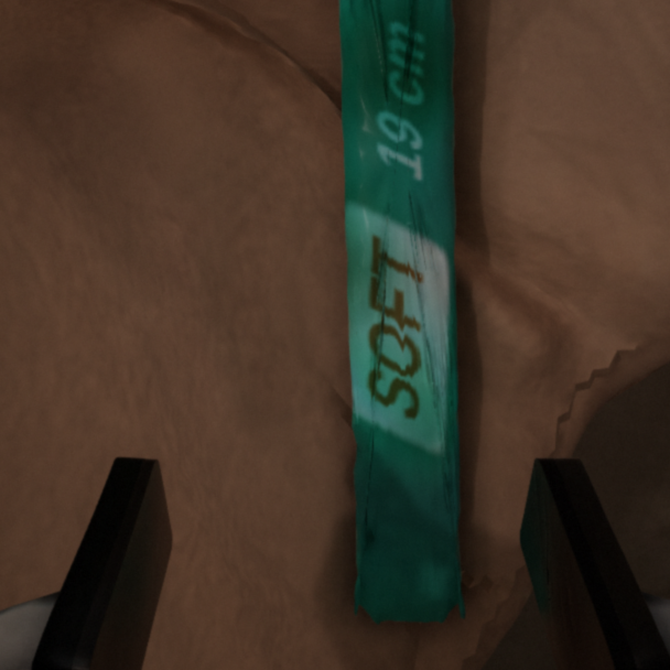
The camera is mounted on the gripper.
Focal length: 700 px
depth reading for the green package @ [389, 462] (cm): 18.3
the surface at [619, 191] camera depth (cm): 18.9
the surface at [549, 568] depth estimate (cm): 10.7
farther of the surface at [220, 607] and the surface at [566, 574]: surface at [220, 607]
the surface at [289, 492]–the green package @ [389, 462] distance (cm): 3.7
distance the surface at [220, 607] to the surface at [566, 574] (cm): 13.3
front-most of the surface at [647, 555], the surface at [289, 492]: surface at [289, 492]
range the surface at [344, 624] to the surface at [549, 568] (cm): 11.1
